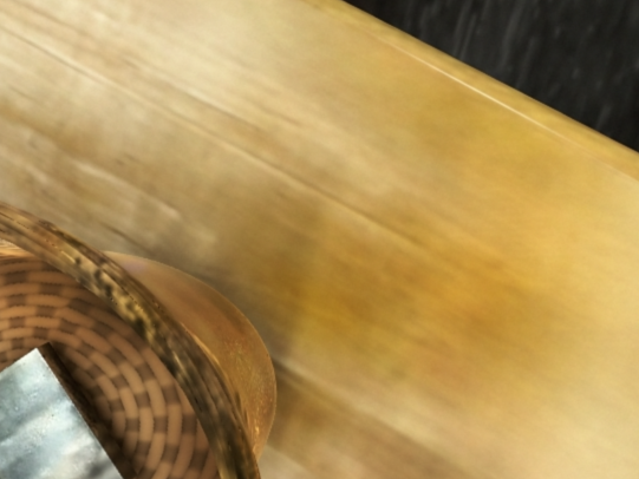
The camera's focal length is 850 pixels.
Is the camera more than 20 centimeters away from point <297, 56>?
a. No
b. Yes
b. Yes
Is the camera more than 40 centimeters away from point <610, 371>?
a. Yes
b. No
b. No
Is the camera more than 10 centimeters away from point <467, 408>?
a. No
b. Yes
b. Yes
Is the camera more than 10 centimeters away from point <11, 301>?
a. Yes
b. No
a. Yes
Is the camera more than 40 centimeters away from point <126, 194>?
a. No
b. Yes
a. No
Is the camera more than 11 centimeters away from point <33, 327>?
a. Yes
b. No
a. Yes
